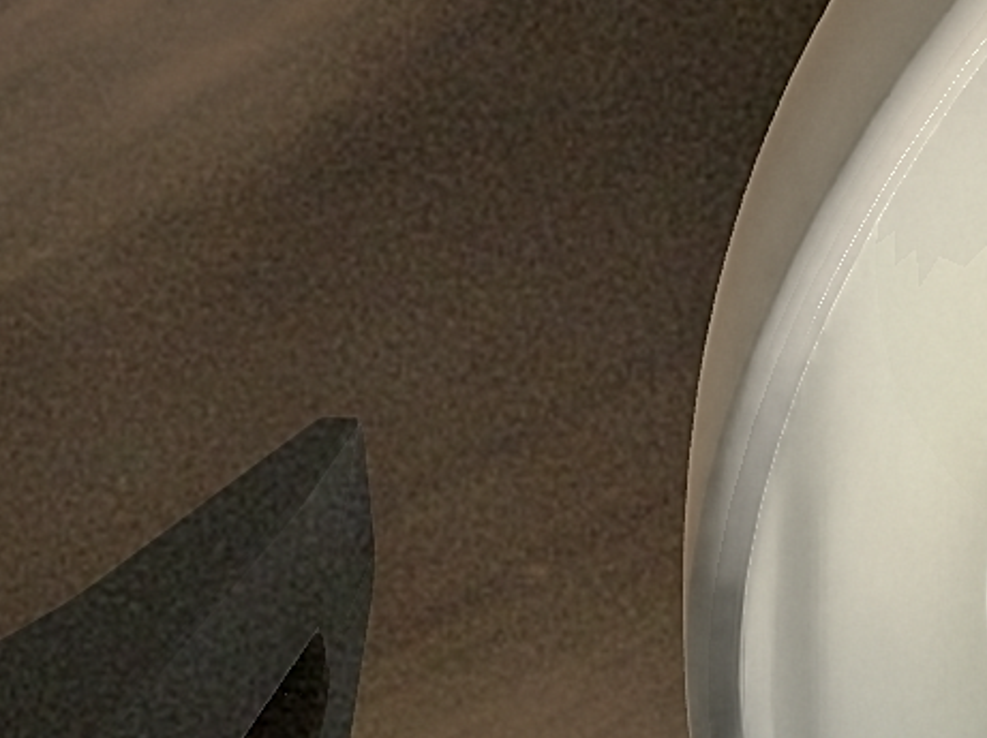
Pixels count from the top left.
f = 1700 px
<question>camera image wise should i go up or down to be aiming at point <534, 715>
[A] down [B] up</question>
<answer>A</answer>
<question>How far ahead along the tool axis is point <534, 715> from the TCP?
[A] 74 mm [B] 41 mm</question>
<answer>B</answer>
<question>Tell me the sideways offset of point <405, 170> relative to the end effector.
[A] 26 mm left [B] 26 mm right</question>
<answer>A</answer>
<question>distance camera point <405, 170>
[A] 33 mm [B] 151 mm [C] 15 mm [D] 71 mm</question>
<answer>B</answer>
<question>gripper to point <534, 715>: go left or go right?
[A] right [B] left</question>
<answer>B</answer>
